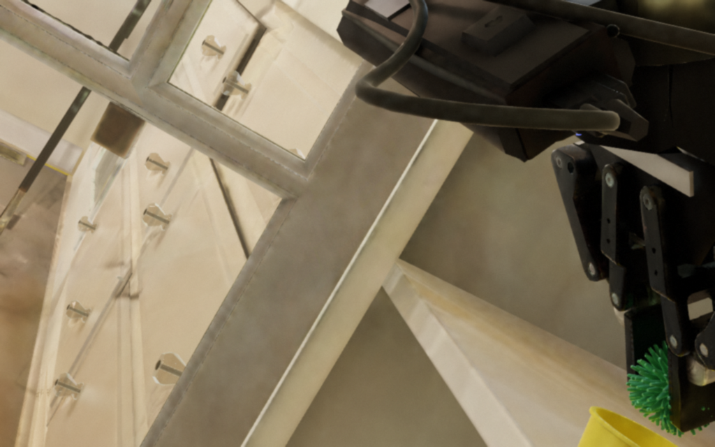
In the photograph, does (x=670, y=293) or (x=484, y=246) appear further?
(x=484, y=246)

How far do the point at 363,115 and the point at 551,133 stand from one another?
385 millimetres

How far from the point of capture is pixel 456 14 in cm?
30.2

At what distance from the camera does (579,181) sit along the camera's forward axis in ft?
1.352

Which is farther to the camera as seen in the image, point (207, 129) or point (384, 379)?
point (384, 379)

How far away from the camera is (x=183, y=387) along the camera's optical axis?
67.4 cm

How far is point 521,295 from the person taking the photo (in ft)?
2.442

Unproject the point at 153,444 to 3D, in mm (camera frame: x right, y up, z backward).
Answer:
(-140, -151, -680)

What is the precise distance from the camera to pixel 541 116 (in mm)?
214

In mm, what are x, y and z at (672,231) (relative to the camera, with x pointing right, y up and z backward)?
(113, -3, -355)

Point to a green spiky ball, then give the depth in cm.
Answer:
[653, 376], 40.4 cm

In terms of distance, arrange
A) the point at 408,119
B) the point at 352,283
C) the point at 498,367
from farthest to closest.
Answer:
the point at 352,283
the point at 408,119
the point at 498,367

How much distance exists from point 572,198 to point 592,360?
0.359 meters

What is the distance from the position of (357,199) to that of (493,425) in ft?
0.665

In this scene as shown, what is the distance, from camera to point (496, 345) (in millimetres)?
619

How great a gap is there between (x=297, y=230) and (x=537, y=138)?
404mm

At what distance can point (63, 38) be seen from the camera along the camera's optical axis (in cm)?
63.2

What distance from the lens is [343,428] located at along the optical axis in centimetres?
74.5
